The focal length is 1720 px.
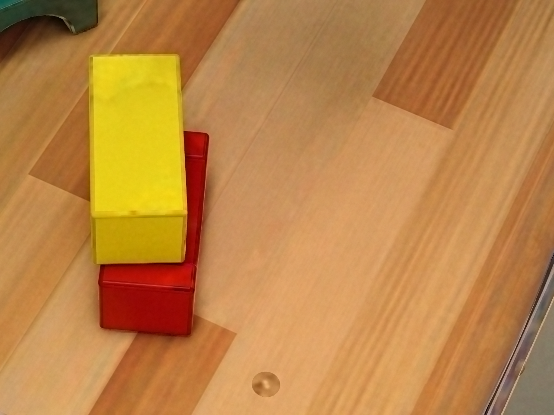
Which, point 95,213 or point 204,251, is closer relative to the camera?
point 95,213

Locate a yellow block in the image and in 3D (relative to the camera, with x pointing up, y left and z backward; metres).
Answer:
[143,225], at (-0.005, 0.039, -0.508)

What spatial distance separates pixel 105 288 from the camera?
0.52 metres

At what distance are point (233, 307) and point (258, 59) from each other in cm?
10.2

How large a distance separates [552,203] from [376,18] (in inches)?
3.81

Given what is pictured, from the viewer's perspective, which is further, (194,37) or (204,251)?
(194,37)

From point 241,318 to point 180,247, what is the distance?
0.147ft

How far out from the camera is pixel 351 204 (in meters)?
0.58

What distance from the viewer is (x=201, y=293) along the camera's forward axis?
0.56 m

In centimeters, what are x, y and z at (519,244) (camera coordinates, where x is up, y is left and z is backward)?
(-1.3, -8.1, -57.6)

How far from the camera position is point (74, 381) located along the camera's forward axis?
1.758 feet

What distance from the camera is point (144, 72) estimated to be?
1.743 feet

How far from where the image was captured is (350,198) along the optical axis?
0.58m

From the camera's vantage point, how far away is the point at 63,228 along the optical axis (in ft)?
1.86

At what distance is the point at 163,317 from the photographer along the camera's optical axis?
537 mm

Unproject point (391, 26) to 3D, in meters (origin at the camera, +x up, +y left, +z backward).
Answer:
(0.066, -0.041, -0.624)

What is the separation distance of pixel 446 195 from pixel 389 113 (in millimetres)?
38

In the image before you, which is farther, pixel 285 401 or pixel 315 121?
pixel 315 121
